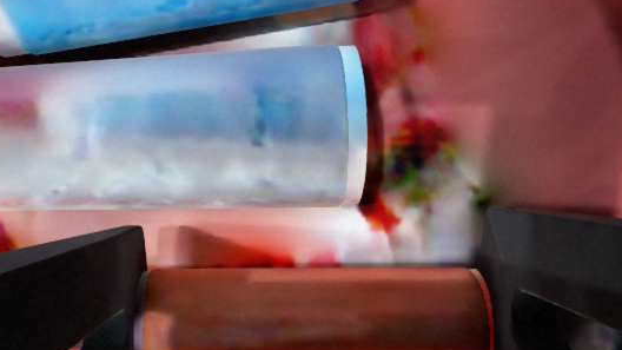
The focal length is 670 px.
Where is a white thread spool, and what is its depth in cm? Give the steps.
Pixel: (81, 110)
Edge pixels: (149, 56), (151, 208)
Apparent size = sqrt((151 - 149)**2 + (208 - 56)**2) = 152 px
True size ~ 2.0 cm
Distance = focal length * true size / apparent size = 670 * 2.0 / 152 = 8.8 cm
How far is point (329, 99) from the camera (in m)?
0.084
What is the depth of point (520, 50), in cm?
10.6
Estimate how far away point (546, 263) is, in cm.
7.6
